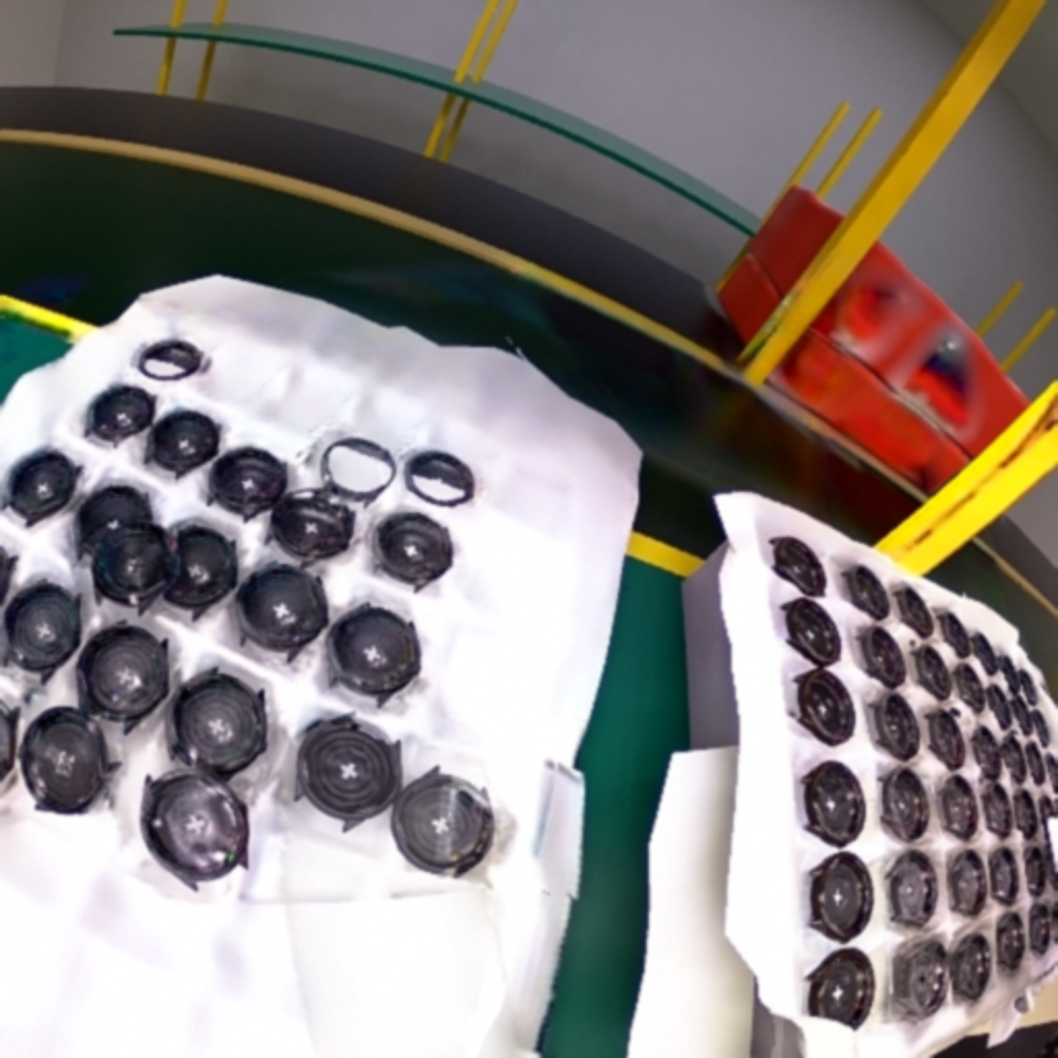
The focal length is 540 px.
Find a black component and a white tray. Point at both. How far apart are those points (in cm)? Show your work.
Black component: pixel (360, 623), depth ~ 25.6 cm
White tray: pixel (763, 804), depth ~ 19.6 cm
Offset in the image plane ~ 19.7 cm
Depth offset = 25.6 - 19.6 = 6.0 cm
Distance = sqrt(offset in the image plane**2 + depth offset**2) = sqrt(19.7**2 + 6.0**2) = 20.6 cm
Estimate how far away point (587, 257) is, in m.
0.76
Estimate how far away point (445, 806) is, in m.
0.22
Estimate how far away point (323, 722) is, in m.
0.22
